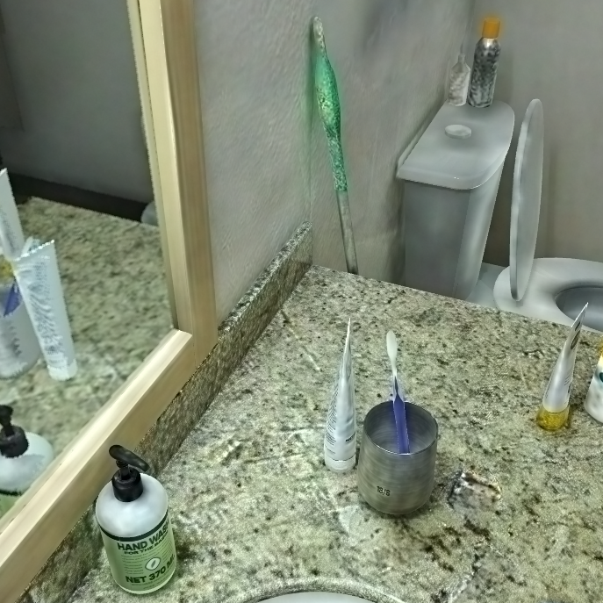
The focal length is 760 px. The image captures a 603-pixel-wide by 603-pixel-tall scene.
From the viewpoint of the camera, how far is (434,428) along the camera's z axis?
0.815 meters

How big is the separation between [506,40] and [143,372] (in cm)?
161.0

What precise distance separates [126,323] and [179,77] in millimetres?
246

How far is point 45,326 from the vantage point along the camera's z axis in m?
0.644

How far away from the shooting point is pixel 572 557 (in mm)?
805

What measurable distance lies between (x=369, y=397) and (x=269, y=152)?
1.143 ft

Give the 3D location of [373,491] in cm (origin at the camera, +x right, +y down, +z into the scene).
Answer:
(7.8, 20.6, 82.0)

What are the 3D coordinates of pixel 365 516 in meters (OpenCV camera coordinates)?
(0.071, 0.240, 0.846)

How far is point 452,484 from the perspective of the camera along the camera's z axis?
88.2 centimetres

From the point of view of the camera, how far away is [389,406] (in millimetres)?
840

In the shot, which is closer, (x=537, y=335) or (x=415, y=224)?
(x=537, y=335)

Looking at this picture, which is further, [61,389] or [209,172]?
[209,172]

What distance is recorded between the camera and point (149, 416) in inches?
32.71

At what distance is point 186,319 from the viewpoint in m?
0.870

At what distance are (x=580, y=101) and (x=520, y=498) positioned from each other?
1493 mm

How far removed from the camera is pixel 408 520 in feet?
2.760

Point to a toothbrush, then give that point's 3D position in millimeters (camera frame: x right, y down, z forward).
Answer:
(391, 350), at (97, 53, 813)

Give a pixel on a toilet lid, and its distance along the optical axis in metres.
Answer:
(532, 168), 1.728 metres

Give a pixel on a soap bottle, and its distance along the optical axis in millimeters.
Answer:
(127, 550), 714 millimeters

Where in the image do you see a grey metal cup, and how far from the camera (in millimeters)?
[398, 484], 799 millimeters

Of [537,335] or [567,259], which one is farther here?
[567,259]
